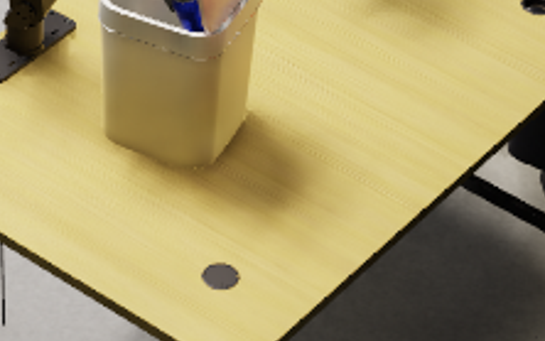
Of the spot at pixel column 104, row 101 and the spot at pixel column 538, row 310, the more remote from the camera is the spot at pixel column 538, row 310.
The white garbage bin near column 177, row 74 appears at a camera distance of 4.48 m.
Measured point to point, the spot at pixel column 531, row 266 and the white garbage bin near column 177, row 74 are 1.32 m apart.
The camera sees the spot at pixel column 421, row 185 at a depth of 4.62 m.
Along the camera's viewing axis, the spot at pixel column 42, row 214 is 4.51 m out.
